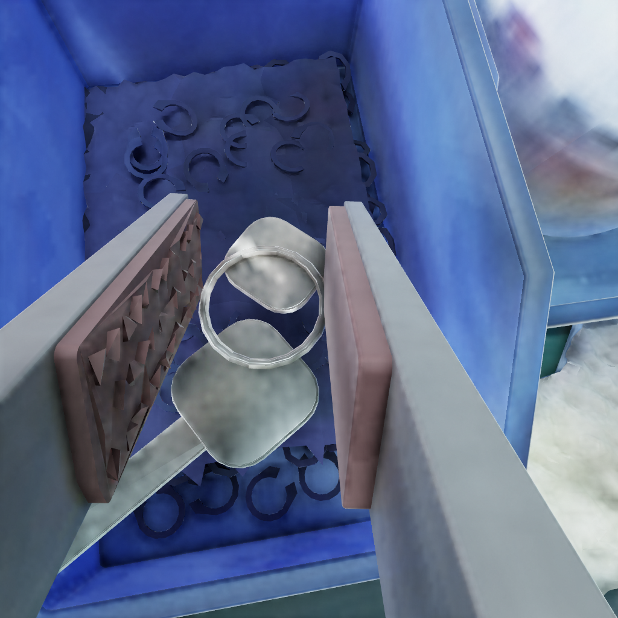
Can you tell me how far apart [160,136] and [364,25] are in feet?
0.284

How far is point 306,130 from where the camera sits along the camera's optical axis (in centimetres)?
17.8

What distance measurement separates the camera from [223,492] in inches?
6.09

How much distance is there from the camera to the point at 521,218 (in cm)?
9.6

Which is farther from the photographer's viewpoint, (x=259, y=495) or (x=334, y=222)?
(x=259, y=495)

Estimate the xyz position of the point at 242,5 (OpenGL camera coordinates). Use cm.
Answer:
(-2.4, 11.0, -17.1)

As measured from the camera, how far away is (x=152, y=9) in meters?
0.168

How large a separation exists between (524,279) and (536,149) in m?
0.065

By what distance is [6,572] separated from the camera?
3.5 cm

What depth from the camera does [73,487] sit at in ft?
0.150

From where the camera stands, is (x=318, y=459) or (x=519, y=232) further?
(x=318, y=459)

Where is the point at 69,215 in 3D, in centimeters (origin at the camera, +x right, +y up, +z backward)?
(-8.1, 3.2, -15.9)

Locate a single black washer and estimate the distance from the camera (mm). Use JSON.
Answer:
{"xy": [168, 490], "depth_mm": 152}

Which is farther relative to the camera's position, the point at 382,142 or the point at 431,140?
the point at 382,142

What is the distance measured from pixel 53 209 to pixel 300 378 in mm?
108

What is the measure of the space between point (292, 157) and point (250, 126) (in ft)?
0.069

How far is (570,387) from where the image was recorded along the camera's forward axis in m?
0.166

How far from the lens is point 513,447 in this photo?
0.367 feet
